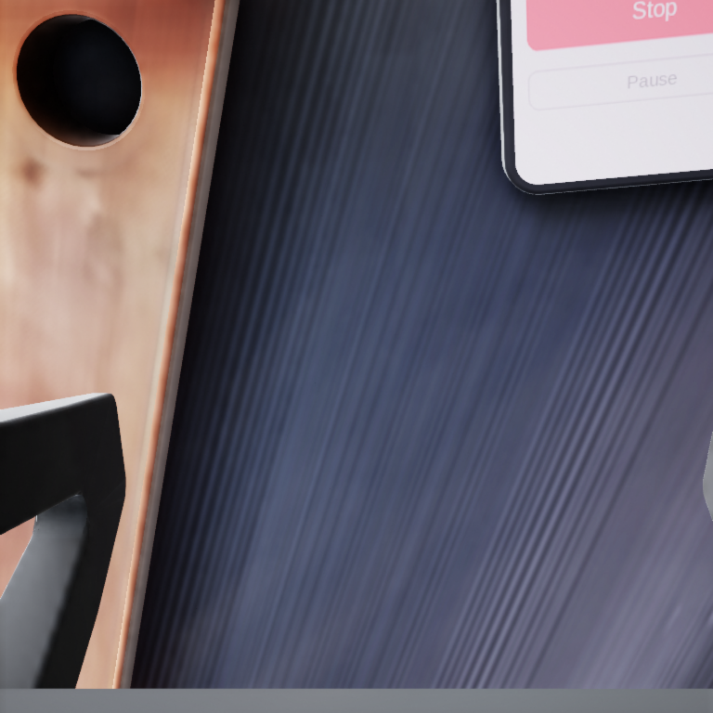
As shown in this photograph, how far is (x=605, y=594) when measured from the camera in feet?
0.893

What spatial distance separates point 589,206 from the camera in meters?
0.227

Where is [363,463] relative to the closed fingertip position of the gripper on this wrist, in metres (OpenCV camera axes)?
(-0.005, 0.022, 0.152)

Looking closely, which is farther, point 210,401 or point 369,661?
point 369,661

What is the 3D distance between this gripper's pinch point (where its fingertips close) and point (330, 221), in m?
0.135

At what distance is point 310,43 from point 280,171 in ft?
0.111

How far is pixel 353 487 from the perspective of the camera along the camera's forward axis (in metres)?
0.261

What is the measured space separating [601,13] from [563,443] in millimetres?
121

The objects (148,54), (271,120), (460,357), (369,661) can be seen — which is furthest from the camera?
(369,661)

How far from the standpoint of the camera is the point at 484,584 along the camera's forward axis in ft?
0.894

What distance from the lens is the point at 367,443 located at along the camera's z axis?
0.256m

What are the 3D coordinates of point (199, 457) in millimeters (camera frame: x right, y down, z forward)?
(-49, 31, 259)

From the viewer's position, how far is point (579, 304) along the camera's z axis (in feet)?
0.778

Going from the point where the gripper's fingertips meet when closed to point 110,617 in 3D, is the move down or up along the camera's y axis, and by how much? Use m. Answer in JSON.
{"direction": "down", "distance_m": 0.069}

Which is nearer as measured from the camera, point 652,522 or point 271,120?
point 271,120

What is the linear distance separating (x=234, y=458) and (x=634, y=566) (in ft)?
0.433

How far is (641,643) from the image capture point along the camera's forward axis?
279 mm

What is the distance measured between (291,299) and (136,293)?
0.147 ft

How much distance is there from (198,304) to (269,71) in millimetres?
68

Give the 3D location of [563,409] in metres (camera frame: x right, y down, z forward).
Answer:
(0.062, 0.016, 0.249)

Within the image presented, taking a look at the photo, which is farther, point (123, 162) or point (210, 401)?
point (210, 401)

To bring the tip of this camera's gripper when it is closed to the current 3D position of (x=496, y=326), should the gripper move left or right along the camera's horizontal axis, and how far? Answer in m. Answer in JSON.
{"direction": "right", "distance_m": 0.033}

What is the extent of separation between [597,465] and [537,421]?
0.079ft

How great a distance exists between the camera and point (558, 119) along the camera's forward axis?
0.210 m

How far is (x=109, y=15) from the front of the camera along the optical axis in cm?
19.2

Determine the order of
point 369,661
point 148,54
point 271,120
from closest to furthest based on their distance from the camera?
point 148,54 → point 271,120 → point 369,661

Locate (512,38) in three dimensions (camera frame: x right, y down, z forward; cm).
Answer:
(3.8, -7.7, 20.4)
